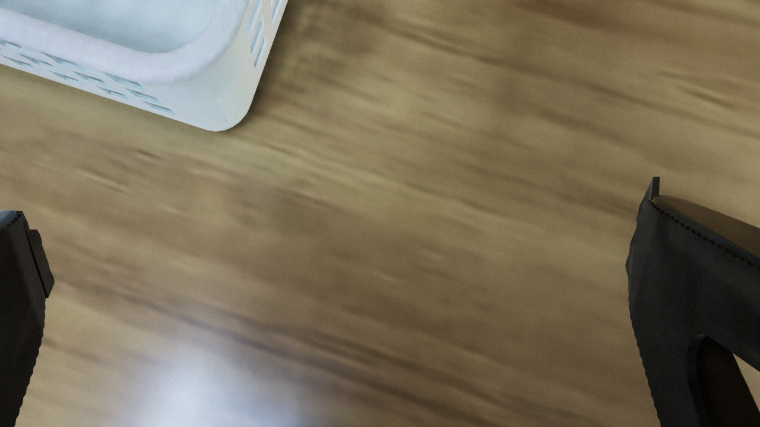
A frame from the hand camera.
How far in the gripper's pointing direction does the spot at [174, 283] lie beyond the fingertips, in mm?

around 69 millimeters

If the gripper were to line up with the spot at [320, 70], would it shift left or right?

left

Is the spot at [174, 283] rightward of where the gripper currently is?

no

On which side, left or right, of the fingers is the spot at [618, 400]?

right

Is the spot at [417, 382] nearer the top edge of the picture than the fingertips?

no

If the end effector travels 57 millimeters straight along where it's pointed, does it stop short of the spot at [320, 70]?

yes

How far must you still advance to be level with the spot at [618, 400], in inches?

around 2 inches

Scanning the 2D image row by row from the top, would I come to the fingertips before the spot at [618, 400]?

yes

